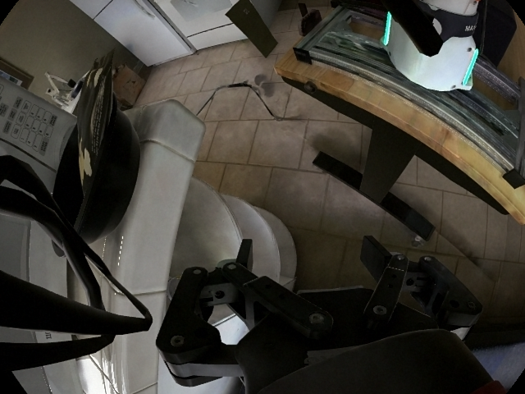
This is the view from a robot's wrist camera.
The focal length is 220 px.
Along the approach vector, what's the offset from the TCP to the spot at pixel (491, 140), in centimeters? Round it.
About 6 centimeters.

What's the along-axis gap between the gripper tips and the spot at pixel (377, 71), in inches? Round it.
About 7 inches.

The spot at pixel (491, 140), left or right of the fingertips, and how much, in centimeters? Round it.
Right: 32 centimeters.

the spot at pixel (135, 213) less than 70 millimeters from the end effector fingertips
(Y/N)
N.

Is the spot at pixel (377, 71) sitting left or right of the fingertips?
Right.

